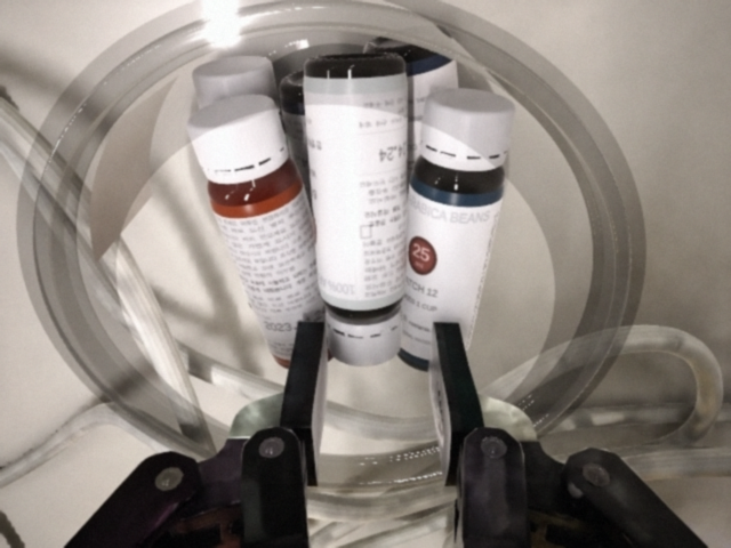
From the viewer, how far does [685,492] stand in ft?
0.940

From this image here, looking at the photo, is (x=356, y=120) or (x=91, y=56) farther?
(x=91, y=56)

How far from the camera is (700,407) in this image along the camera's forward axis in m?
0.213

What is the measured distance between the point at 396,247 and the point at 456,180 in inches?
0.86

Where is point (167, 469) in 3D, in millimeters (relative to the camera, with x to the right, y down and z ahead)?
(-38, 38, 102)

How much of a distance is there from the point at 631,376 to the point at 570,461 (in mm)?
151

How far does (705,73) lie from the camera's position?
15.8 centimetres

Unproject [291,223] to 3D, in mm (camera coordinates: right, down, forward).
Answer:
(-18, -13, 132)

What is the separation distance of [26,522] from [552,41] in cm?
34.4

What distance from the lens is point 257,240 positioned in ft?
0.430

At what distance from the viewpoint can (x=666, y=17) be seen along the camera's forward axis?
0.490 ft

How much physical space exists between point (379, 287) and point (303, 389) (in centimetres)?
3.2

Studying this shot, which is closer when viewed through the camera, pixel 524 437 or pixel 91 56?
pixel 524 437

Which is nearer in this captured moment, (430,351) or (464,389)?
(464,389)

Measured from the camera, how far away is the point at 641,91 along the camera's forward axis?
0.529 feet

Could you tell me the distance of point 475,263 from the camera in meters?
0.137

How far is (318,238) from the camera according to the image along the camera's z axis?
13.4cm
